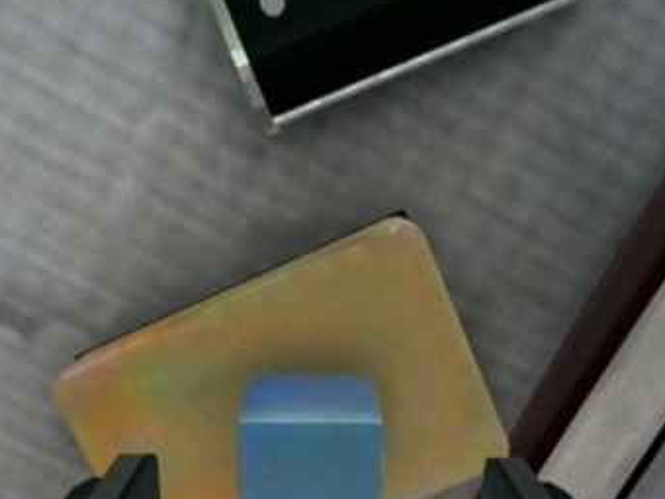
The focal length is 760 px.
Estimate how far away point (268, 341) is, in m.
0.198
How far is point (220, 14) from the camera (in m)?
0.161
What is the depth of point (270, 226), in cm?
22.1
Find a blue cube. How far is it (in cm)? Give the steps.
Pixel: (335, 484)
Endpoints: (237, 464), (382, 464)
Apparent size = 382 - 237 = 145 px
Physical size ≈ 3.2 cm
Distance from the camera = focal length · physical size / apparent size = 760 · 3.2 / 145 = 16.8 cm
